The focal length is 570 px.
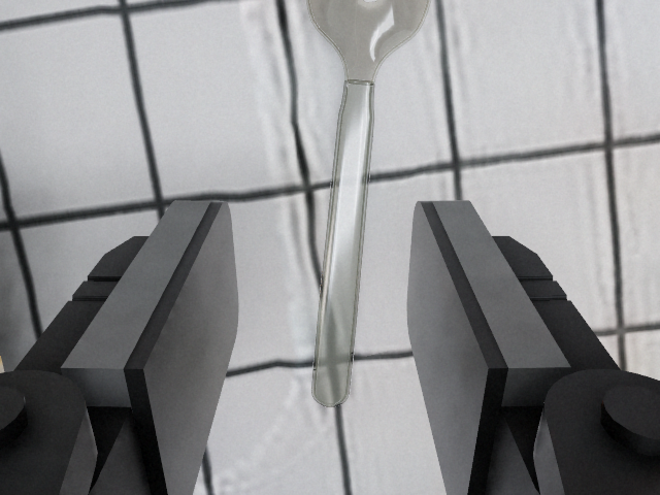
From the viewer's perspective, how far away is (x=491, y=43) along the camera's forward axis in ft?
0.451

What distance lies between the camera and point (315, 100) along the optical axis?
14.1cm

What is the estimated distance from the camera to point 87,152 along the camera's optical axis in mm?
144

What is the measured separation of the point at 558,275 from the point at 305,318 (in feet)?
0.217

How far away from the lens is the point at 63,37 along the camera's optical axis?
139 mm

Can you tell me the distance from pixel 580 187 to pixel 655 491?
0.120m

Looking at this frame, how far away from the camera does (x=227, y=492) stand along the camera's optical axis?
0.515 feet

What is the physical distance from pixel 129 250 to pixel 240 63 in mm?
82

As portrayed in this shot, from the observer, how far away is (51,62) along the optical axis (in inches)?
5.51

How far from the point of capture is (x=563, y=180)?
14.2 cm

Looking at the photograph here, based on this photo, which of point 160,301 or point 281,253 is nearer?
point 160,301

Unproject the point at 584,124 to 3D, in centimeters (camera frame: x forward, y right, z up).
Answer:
(14.0, 6.3, 3.0)

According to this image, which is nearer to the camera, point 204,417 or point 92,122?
point 204,417

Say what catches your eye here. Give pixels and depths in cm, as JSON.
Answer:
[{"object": "grey spoon", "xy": [354, 39], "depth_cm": 13.6}]

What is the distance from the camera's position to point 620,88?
0.139m

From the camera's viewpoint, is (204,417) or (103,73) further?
(103,73)

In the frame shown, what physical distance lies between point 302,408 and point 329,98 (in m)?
0.082

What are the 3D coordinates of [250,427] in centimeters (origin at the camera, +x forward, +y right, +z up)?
(15.4, -2.2, -4.9)
